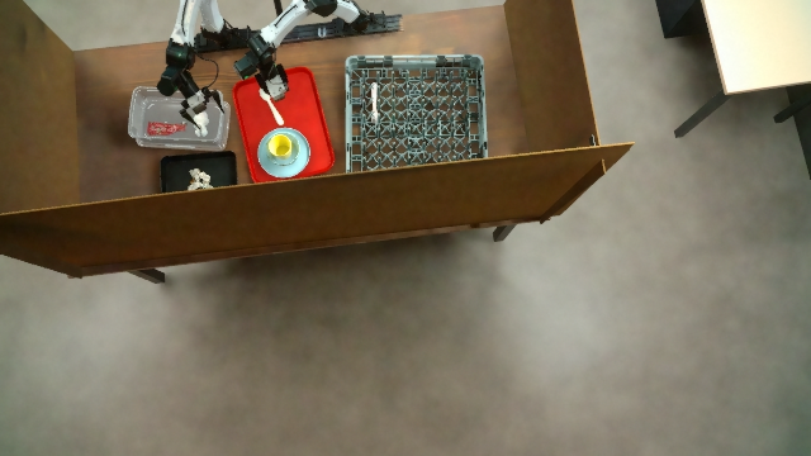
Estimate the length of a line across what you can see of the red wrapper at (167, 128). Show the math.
Real size ≈ 13.4 cm
Opposite edges: (146, 128), (184, 128)
Apparent size = 184 - 146 = 38 px
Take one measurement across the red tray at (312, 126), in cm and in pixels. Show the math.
Real size ≈ 30.2 cm
Opposite edges: (242, 136), (324, 116)
Apparent size = sqrt((324 - 242)^2 + (136 - 116)^2) = 84 px
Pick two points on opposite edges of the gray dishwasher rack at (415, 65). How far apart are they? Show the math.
Real size ≈ 49.6 cm
Opposite edges: (346, 114), (485, 112)
Apparent size = sqrt((485 - 346)^2 + (114 - 112)^2) = 139 px
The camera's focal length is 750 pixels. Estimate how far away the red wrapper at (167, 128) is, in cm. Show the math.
Depth = focal length * real size / apparent size = 750 * 13.4 / 38 = 264.5 cm
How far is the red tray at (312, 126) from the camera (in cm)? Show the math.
Depth = focal length * real size / apparent size = 750 * 30.2 / 84 = 269.6 cm
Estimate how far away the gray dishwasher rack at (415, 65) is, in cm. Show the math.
Depth = focal length * real size / apparent size = 750 * 49.6 / 139 = 267.6 cm
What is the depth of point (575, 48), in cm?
209.3
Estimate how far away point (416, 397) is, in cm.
330.3
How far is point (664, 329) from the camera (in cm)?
338.7
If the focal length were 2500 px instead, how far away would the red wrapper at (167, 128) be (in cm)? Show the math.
Depth = focal length * real size / apparent size = 2500 * 13.4 / 38 = 881.6 cm
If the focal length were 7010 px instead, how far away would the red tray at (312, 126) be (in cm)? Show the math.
Depth = focal length * real size / apparent size = 7010 * 30.2 / 84 = 2520.3 cm
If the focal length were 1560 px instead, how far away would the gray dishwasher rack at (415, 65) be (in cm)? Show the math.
Depth = focal length * real size / apparent size = 1560 * 49.6 / 139 = 556.7 cm
